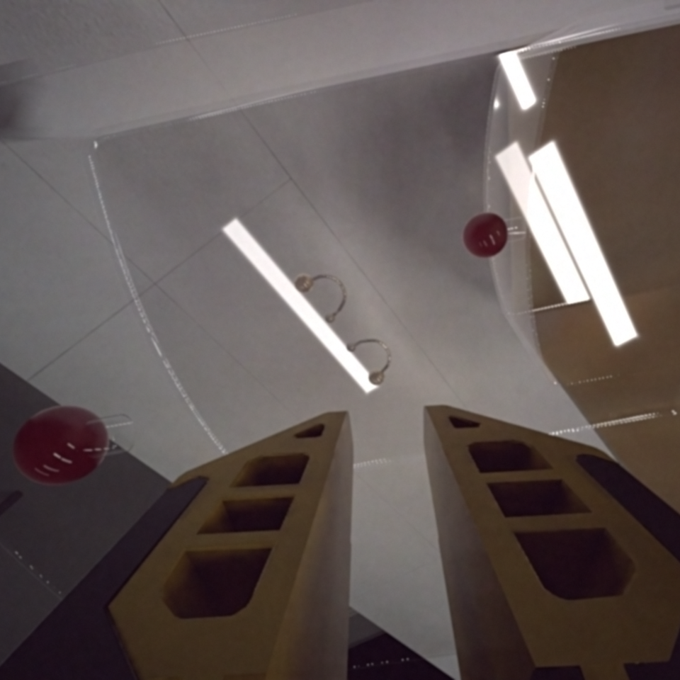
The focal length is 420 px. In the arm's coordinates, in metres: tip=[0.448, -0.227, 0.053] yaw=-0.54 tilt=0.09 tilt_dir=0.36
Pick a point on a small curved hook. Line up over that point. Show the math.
Small curved hook: at (304, 279)
Going straight down, the gripper lands at: (378, 364)
Error right in the image ~ -0.017 m
Error up in the image ~ 0.029 m
Image right, in the arm's axes = (cos(yaw), sin(yaw)) = (cos(-0.54), sin(-0.54)) = (0.858, -0.514)
Image up, in the arm's axes = (-sin(yaw), cos(yaw)) = (0.514, 0.858)
Move = error right * image right + error up * image up = -0.017 * (0.858, -0.514) + 0.029 * (0.514, 0.858) = (0.000, 0.034) m
New position = tip + move = (0.448, -0.227) + (0.000, 0.034) = (0.448, -0.193) m
Length of the move = sqrt(0.000**2 + 0.034**2) = 0.034 m
Lined up before the move (within 0.02 m)? 0.034 >= 0.02, so no
